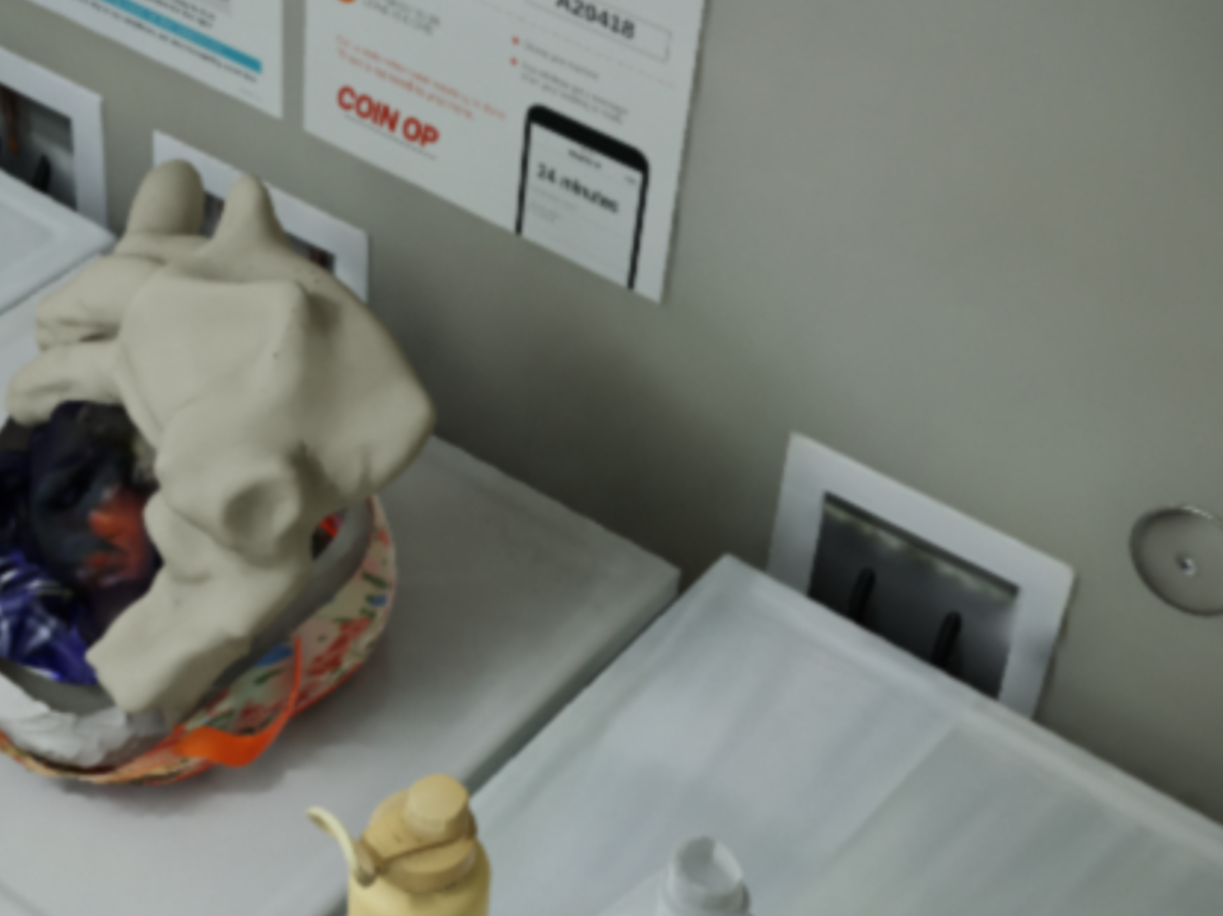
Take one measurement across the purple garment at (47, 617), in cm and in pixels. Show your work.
Real size ~ 6.8 cm
Endpoints: (24, 668), (62, 586)
Size in pixels = sqrt((62 - 24)**2 + (668 - 586)**2) = 90 px
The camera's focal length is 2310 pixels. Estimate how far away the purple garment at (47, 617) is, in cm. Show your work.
Distance from the camera = focal length * real size / size in pixels = 2310 * 6.8 / 90 = 174.5 cm
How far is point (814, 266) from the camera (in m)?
1.945
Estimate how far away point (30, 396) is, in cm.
178.3
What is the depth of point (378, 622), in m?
1.845
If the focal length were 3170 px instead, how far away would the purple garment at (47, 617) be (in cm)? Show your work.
Distance from the camera = focal length * real size / size in pixels = 3170 * 6.8 / 90 = 239.5 cm
